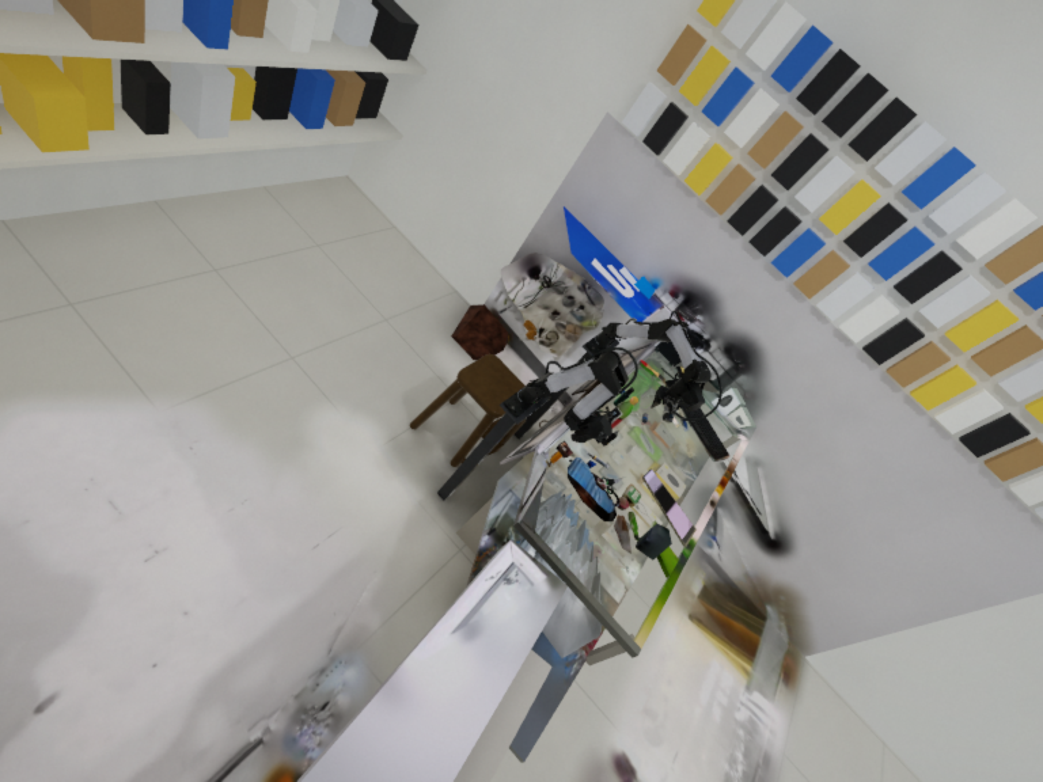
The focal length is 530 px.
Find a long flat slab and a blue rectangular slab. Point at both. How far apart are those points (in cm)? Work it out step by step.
Long flat slab: at (671, 507), depth: about 200.0 cm
Blue rectangular slab: at (640, 303), depth: about 255.6 cm
Difference in the image plane: about 86.0 cm
Depth difference = 255.6 - 200.0 = 55.6 cm
Distance = sqrt(difference in the image plane^2 + depth difference^2) = sqrt(86.0^2 + 55.6^2) = 102.4 cm
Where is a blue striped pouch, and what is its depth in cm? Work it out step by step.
Pixel: (577, 467)
Edge pixels: (569, 467), (616, 514)
Span in pixels = sqrt((616 - 569)^2 + (514 - 467)^2) = 66 px
Real span: about 24.1 cm
Depth = focal length * real span / span in pixels = 530 * 24.1 / 66 = 193.5 cm
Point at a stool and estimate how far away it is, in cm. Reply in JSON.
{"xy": [485, 387], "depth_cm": 236.7}
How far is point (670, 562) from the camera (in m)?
1.82
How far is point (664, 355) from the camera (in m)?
2.56
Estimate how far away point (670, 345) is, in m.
2.52
